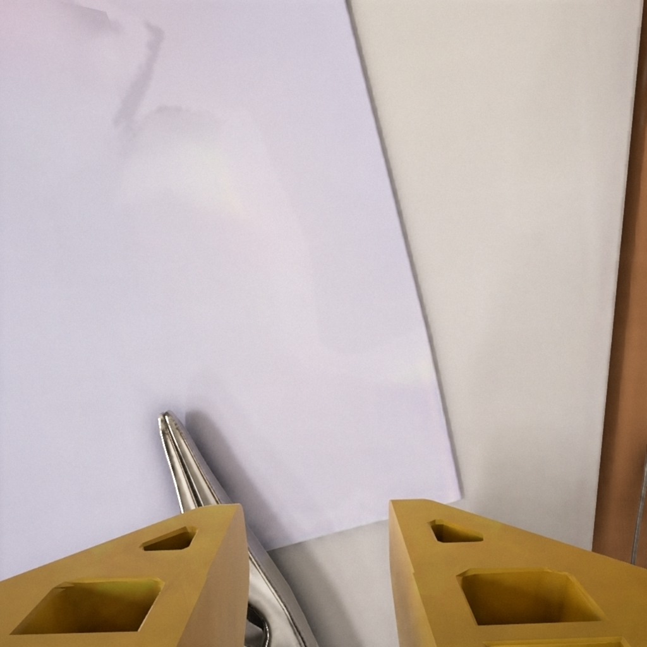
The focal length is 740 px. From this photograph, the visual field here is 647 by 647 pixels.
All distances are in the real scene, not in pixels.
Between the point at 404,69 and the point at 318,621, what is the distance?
0.364ft

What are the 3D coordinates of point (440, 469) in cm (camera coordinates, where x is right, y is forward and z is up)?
(2.3, 14.6, -2.9)

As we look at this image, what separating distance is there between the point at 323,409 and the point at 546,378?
4.4cm

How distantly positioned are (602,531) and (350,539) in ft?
0.18

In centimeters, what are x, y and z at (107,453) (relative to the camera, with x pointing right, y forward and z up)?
(-4.2, 14.5, -2.6)

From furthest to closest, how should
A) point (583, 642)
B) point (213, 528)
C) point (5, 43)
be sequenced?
1. point (5, 43)
2. point (213, 528)
3. point (583, 642)

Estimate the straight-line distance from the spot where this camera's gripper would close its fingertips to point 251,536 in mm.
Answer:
50

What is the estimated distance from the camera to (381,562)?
15.2 centimetres

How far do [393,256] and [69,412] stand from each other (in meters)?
0.07

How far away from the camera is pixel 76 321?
14.0 centimetres

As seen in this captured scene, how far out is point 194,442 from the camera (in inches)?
5.71

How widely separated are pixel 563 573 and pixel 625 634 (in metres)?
0.01

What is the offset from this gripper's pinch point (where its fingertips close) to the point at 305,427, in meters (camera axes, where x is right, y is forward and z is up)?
(-0.002, 0.047, 0.007)

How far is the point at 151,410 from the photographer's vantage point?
0.14 meters

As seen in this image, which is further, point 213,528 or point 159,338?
point 159,338

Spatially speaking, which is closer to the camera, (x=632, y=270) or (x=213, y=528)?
(x=213, y=528)

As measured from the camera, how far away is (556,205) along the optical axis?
0.14 meters

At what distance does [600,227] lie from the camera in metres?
0.14

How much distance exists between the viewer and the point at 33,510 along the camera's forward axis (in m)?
0.15

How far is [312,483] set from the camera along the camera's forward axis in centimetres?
14.7

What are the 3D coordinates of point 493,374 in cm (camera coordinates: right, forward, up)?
(3.3, 14.4, -1.0)

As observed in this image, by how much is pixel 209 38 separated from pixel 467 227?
5.8 centimetres

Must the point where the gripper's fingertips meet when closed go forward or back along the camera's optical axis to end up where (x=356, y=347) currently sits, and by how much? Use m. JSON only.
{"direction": "forward", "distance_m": 0.044}

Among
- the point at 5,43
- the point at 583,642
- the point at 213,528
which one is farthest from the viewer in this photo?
the point at 5,43

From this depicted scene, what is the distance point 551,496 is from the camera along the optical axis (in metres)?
0.15

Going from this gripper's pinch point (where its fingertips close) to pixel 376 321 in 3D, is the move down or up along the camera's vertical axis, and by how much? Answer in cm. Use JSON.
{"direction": "up", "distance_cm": 2.8}
